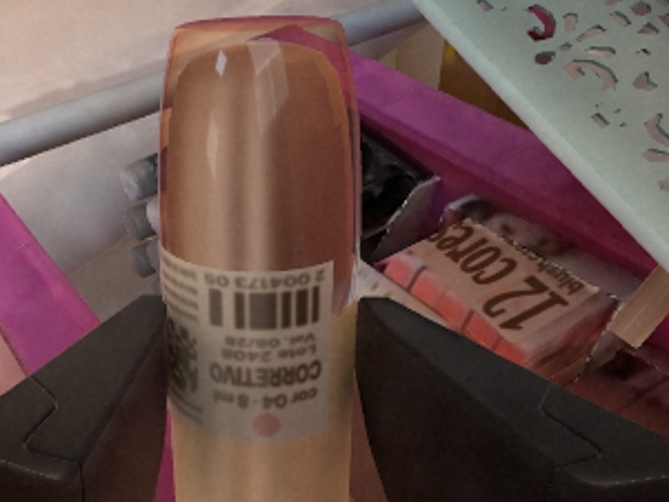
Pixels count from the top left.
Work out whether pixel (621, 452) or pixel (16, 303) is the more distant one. pixel (16, 303)
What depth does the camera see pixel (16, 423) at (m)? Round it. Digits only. 0.06
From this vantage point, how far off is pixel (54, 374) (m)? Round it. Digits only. 0.07
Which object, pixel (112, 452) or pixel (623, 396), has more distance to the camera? pixel (623, 396)
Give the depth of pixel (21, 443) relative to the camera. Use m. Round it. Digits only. 0.06
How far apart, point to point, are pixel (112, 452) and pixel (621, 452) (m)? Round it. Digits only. 0.04
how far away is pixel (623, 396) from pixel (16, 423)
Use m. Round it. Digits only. 0.40
